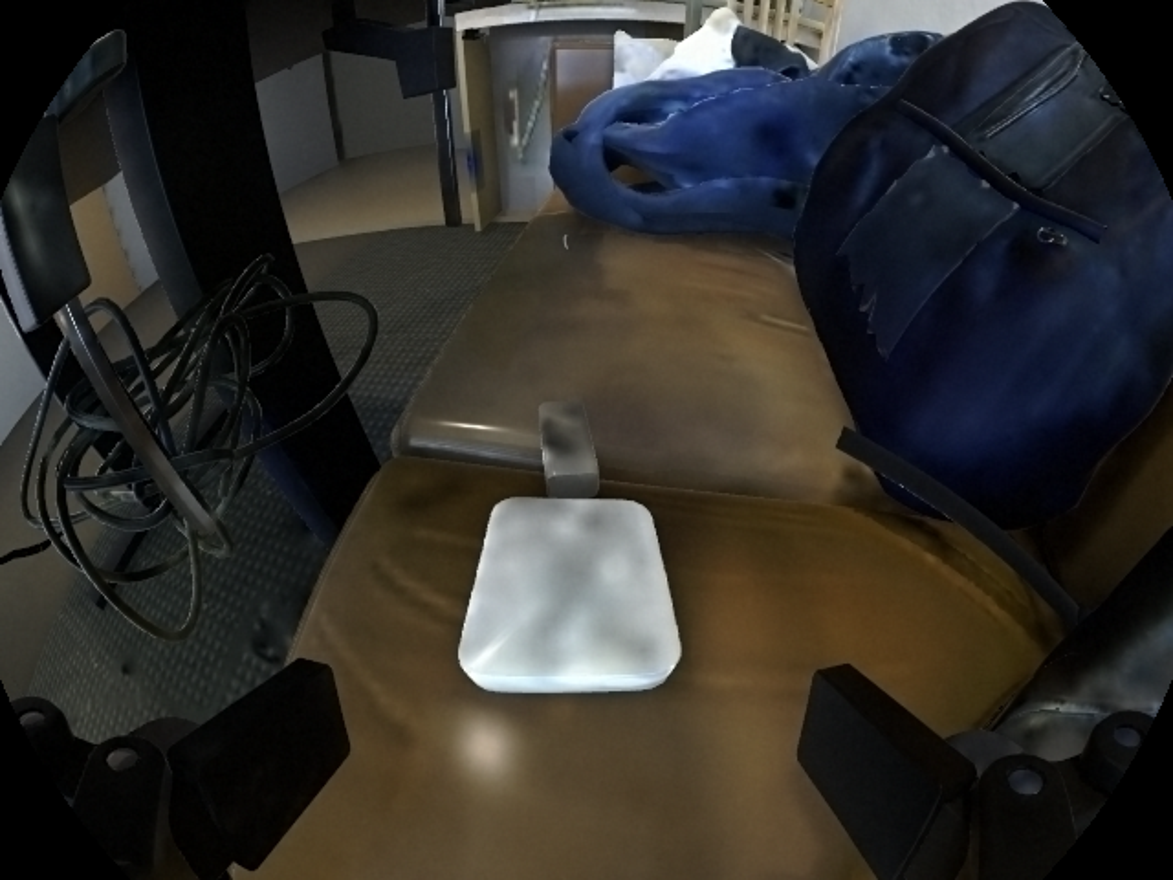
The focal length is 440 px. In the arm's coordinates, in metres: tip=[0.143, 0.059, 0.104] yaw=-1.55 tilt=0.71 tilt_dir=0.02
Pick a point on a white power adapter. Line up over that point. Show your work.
White power adapter: at (596, 561)
Spot straight below the gripper: (577, 729)
Error right in the image ≈ 0.007 m
Error up in the image ≈ 0.059 m
Image right, in the arm's axes = (cos(yaw), sin(yaw)) = (cos(-1.55), sin(-1.55)) = (0.021, -1.000)
Image up, in the arm's axes = (-sin(yaw), cos(yaw)) = (1.000, 0.021)
Move = error right * image right + error up * image up = 0.007 * (0.021, -1.000) + 0.059 * (1.000, 0.021) = (0.059, -0.006) m
Target = tip + move = (0.143, 0.059) + (0.059, -0.006) = (0.202, 0.053) m
Length of the move = sqrt(0.059^2 + (-0.006)^2) = 0.059 m
Lined up already (within 0.02 m)? 0.059 >= 0.02, so no
